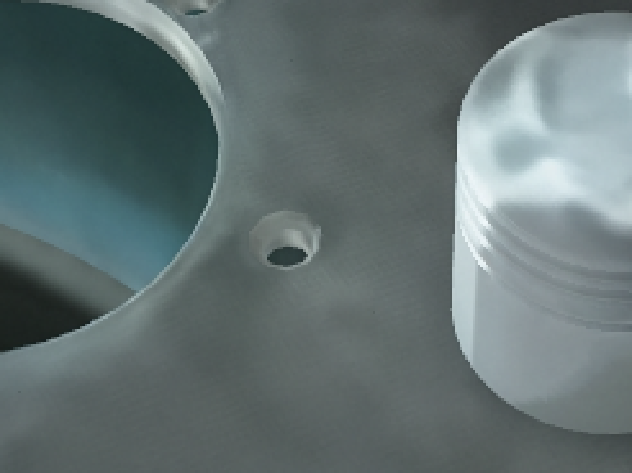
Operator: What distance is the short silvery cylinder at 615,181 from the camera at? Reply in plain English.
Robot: The camera is 10.3 inches from the short silvery cylinder at 615,181.
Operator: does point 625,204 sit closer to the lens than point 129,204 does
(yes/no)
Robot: Yes
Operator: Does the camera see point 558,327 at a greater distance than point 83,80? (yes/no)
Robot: No
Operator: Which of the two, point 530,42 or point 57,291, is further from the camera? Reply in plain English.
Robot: It's point 57,291.
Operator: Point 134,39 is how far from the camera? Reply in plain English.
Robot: It's roughly 20.6 inches from the lens.
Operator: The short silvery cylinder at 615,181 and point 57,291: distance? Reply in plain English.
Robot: 13.3 inches
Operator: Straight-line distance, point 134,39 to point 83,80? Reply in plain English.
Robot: 1.1 inches
